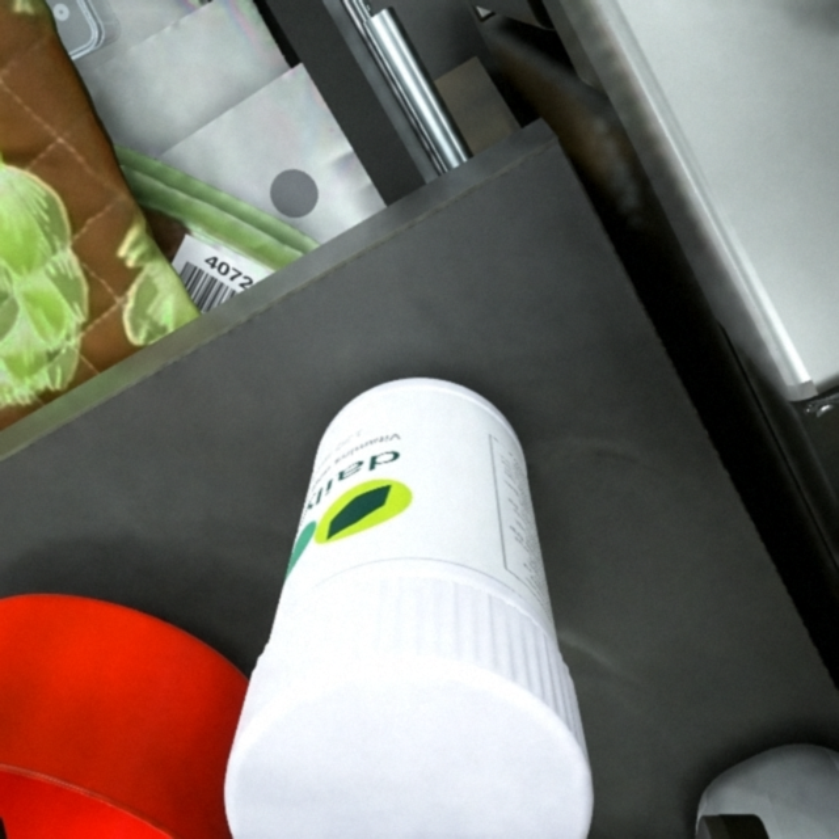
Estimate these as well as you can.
What lateral correction lines the TCP up with the surface at (x=235, y=310)? Use a full sentence.
Lining my fingers up with the surface at (x=235, y=310) takes a sideways move of 0.037m to the left.
By how much should the gripper move forward to bring its tips level with the surface at (x=235, y=310)? Use a full sentence.
Along where the gripper points, the separation between its tips and the surface at (x=235, y=310) is 0.133m.
For the fingers to point straight at the surface at (x=686, y=140), how much horizontal and vertical travel is needed? Use a full sentence.
To point right at the surface at (x=686, y=140), I need to shift 0.047m to the right and 0.078m up.
How far past the fingertips, in the pointing direction, is the surface at (x=686, y=140)? Use a full sentence.
Measured along the approach axis, the fingertips are short of the surface at (x=686, y=140) by 0.049m.
In this picture, the surface at (x=771, y=787) is left of the gripper or right? Use a full sentence.
In the photo, the surface at (x=771, y=787) is found to the right of the gripper.
Teleop check — nudging the hand 0.2m forward, would it still be short of the surface at (x=771, y=787)?
no
